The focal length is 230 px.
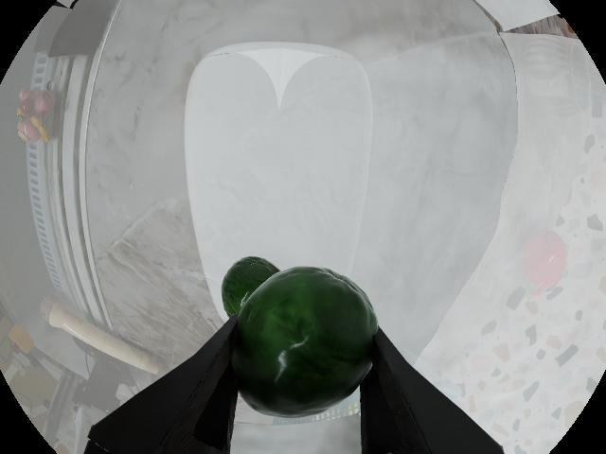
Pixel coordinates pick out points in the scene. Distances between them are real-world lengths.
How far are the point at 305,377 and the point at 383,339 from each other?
33mm

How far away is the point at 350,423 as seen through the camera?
0.509ft

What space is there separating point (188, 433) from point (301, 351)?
44 millimetres

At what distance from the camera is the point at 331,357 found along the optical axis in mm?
68

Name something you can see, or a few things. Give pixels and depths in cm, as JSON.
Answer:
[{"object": "dark green round fruit", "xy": [299, 352], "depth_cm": 6.7}]

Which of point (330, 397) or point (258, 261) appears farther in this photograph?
point (258, 261)

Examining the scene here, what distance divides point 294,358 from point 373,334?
0.033m

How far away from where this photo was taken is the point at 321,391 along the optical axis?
0.067 metres

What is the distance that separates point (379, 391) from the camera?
7.5cm

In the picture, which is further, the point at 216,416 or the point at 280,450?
the point at 280,450

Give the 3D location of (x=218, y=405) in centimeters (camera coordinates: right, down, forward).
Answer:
(-3.5, 7.3, 7.0)

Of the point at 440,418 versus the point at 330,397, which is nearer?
the point at 440,418

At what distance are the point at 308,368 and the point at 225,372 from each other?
0.132 feet

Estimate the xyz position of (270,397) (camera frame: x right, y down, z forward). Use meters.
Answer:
(-0.012, 0.064, 0.069)

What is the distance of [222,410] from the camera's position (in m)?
0.069

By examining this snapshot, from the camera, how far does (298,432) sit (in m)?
0.151

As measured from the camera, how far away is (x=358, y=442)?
135 mm

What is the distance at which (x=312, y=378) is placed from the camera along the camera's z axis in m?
0.066
